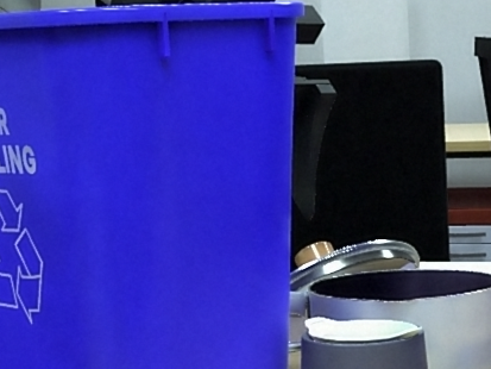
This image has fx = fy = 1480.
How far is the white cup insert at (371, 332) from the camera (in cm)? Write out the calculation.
True size ≈ 8.0 cm
Opposite edges: (307, 330), (416, 334)
Size in the image = √((416 − 307)² + (334 − 330)²) = 109 px
Distance = focal length × true size ÷ size in the image = 1480 × 8.0 ÷ 109 = 108.6 cm
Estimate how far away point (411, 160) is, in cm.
290.1
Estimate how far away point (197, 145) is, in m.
0.96
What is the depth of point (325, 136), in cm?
294.5
